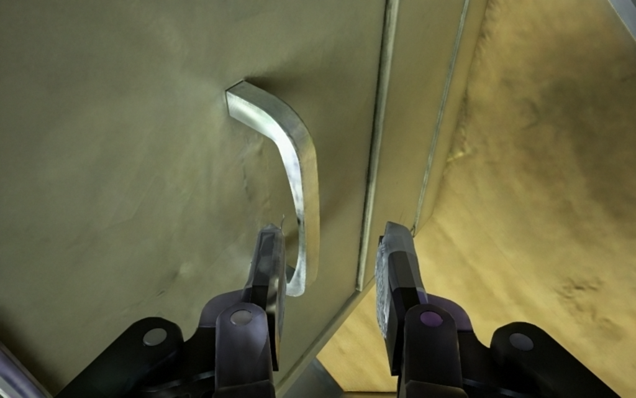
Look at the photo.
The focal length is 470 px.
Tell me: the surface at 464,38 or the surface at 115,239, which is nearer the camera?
the surface at 115,239
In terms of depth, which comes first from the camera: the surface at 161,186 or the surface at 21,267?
the surface at 21,267
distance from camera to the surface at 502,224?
0.397 m
